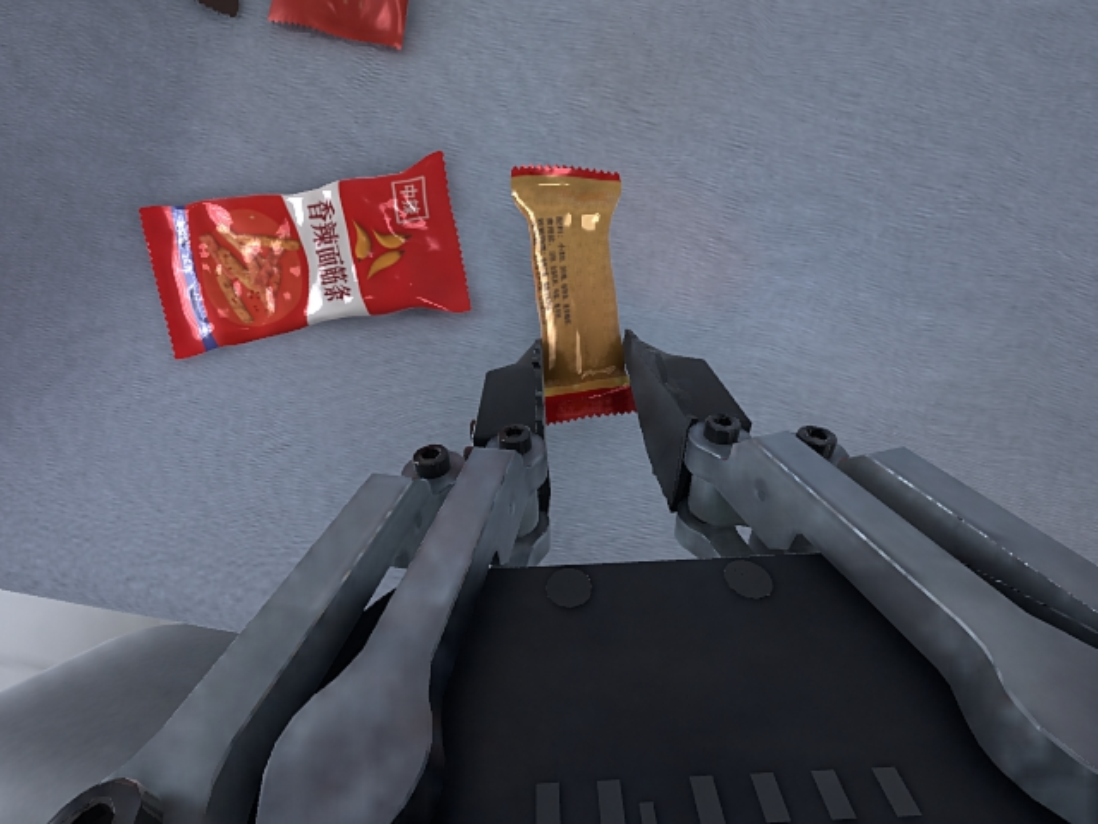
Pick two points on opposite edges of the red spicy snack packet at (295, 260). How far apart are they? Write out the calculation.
Actual size ≈ 12.7 cm
Opposite edges: (157, 286), (457, 230)
Size in the image = √((457 − 157)² + (286 − 230)²) = 305 px
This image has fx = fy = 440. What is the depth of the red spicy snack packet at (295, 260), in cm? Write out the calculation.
Depth = focal length × actual size / size in the image = 440 × 12.7 / 305 = 18.3 cm
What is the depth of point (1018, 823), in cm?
3.0
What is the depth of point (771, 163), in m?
0.184
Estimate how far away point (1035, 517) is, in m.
0.186
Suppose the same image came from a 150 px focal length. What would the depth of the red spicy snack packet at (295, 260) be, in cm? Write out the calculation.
Depth = focal length × actual size / size in the image = 150 × 12.7 / 305 = 6.2 cm
